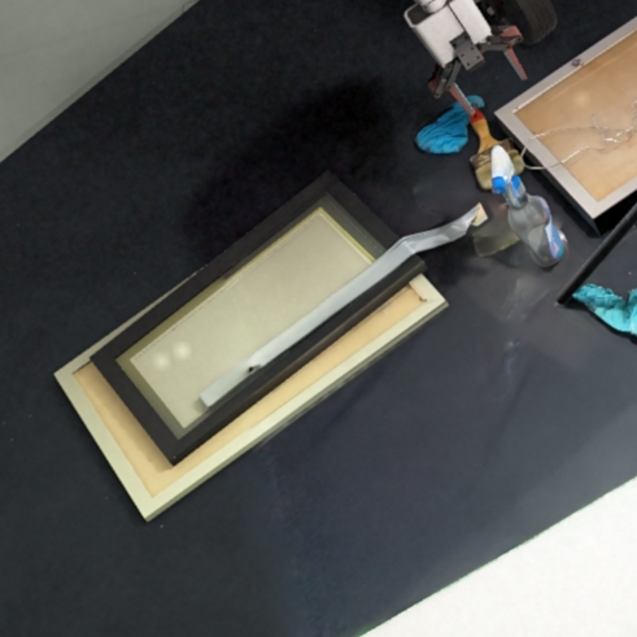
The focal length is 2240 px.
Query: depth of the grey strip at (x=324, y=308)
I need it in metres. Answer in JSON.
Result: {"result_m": 3.22}
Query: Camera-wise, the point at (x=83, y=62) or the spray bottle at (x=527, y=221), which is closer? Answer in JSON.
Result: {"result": "spray bottle at (x=527, y=221)"}
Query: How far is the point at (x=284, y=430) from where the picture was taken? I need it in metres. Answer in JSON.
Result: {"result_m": 3.13}
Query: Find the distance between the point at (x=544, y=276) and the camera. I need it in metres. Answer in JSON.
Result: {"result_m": 3.12}
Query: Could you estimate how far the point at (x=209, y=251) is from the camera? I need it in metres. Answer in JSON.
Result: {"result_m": 3.44}
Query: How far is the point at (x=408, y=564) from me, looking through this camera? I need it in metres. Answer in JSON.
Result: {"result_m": 2.89}
